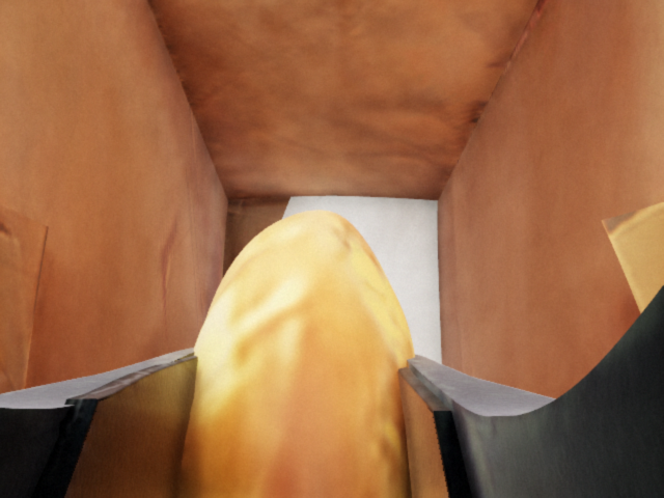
[request] If I'm looking through this camera, how far away is point (450, 91) (millimetres)? Answer in a sentence.
[reply] The z-distance from the camera to point (450, 91) is 246 millimetres.
[request] what is distance of point (585, 157) to the camera
Report lengths in millimetres. Answer in a sentence.
[reply] Measured from the camera, point (585, 157) is 179 millimetres away.
[request] Is point (273, 92) or is point (335, 384) the farther one from the camera? Answer in a sentence.
[reply] Out of point (273, 92) and point (335, 384), the one further from the camera is point (273, 92).
